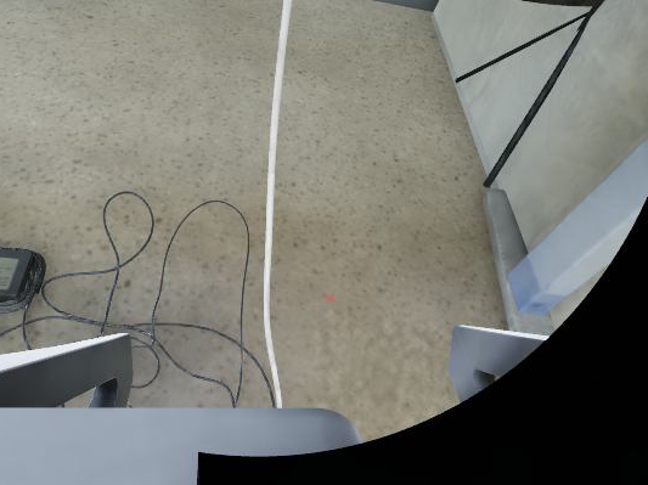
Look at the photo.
How far should I advance the hand so its fingertips are level with the spot at 266,294?
=> 384 millimeters
